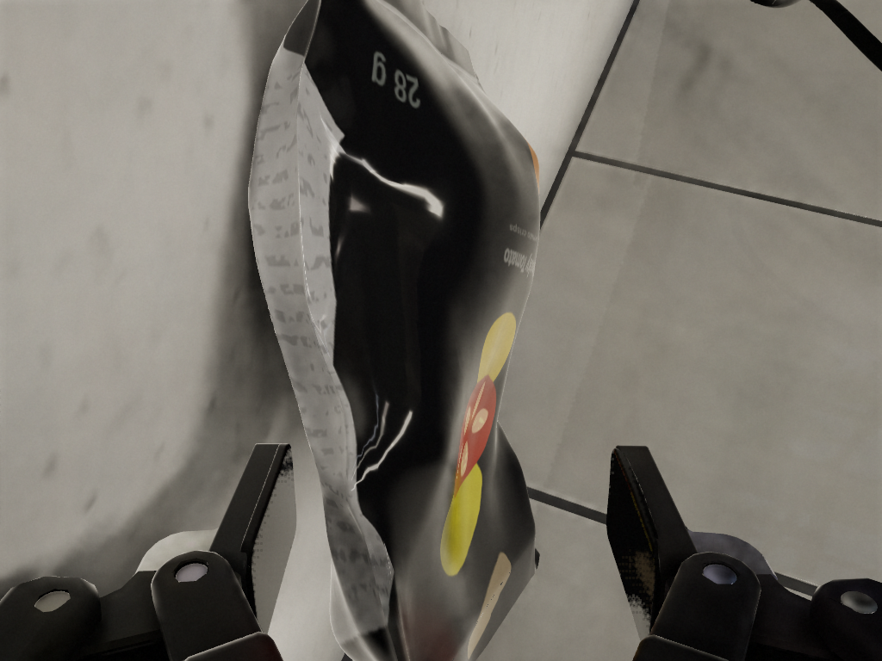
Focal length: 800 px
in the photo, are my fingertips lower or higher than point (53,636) Higher.
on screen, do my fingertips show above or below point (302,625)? Above.
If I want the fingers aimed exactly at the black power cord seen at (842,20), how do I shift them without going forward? 18.2 centimeters to the right, 8.7 centimeters up.
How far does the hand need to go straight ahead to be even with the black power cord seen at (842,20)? 24.5 centimeters.
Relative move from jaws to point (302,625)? 4.6 centimeters to the left, 9.0 centimeters down, 5.2 centimeters forward.
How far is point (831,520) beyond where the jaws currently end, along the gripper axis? 12.4 centimeters.
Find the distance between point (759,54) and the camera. 48.9 centimeters.
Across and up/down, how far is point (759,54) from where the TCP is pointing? 19.2 centimeters to the right, 6.5 centimeters up.
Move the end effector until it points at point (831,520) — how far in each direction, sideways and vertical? 15.7 centimeters to the right, 10.1 centimeters down.
